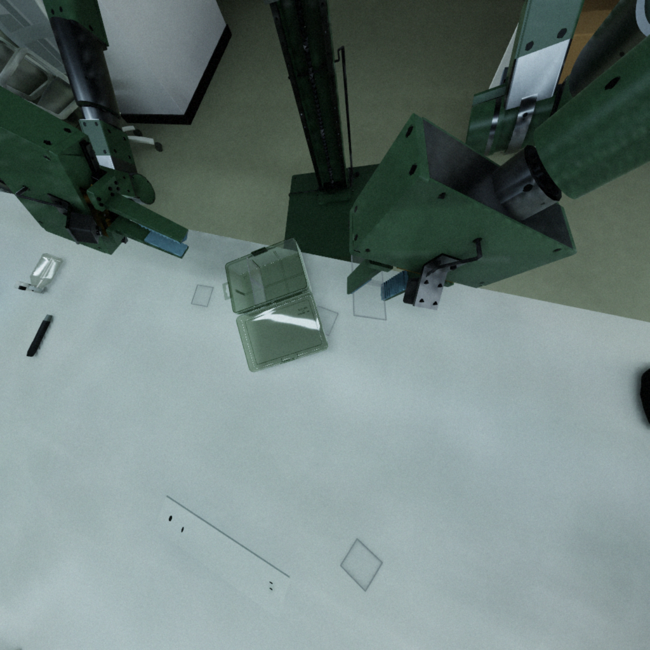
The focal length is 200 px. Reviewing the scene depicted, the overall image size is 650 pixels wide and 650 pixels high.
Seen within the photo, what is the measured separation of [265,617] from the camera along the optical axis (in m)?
0.33

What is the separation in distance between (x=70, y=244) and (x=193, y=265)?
0.48 meters

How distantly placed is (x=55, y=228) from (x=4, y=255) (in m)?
0.85

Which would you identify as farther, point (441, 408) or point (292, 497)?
point (292, 497)

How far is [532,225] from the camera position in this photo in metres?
0.13

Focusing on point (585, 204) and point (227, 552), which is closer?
point (227, 552)

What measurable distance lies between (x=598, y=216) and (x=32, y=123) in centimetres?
187.2

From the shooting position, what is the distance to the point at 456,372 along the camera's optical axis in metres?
0.34

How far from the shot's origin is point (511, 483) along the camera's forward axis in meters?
0.30

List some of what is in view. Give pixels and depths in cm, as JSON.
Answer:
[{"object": "clear grey-green hinged box", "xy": [283, 318], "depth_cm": 39.2}, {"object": "translucent bottle", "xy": [45, 271], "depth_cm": 57.4}, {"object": "clear rectangular sheet", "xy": [358, 553], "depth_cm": 31.9}]

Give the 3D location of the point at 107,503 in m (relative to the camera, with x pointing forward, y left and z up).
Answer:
(0.430, 0.475, -0.389)

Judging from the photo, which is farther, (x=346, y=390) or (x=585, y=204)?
(x=585, y=204)

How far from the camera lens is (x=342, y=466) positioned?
349 mm

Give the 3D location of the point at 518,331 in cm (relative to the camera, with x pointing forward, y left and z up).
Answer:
(33.2, -32.7, -1.1)

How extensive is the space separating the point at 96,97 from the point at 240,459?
2.586ft

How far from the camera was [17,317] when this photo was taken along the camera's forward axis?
0.60 meters

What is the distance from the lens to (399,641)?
292mm

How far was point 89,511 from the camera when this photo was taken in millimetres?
434
